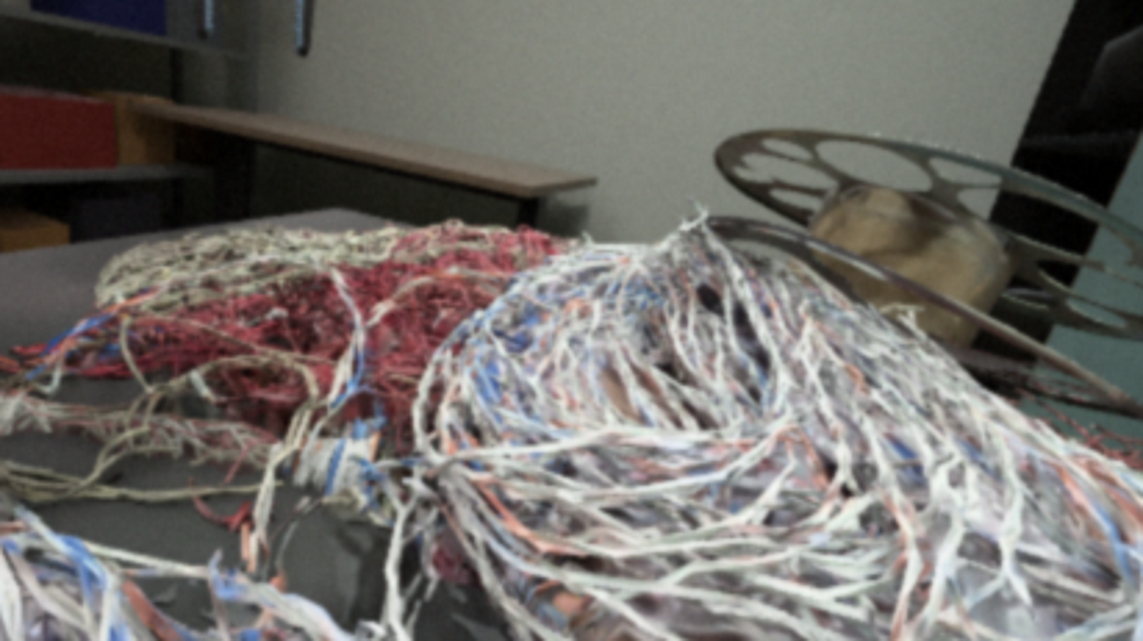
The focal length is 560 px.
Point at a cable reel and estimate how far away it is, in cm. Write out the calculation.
Pixel: (941, 245)
Edges: (730, 136), (1139, 341)
Size in the image = sqrt((1139 - 730)**2 + (341 - 136)**2) = 457 px
True size ~ 28.5 cm
Depth = focal length * true size / size in the image = 560 * 28.5 / 457 = 34.9 cm
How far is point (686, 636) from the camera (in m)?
0.13
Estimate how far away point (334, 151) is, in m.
1.50
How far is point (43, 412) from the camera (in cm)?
22.8
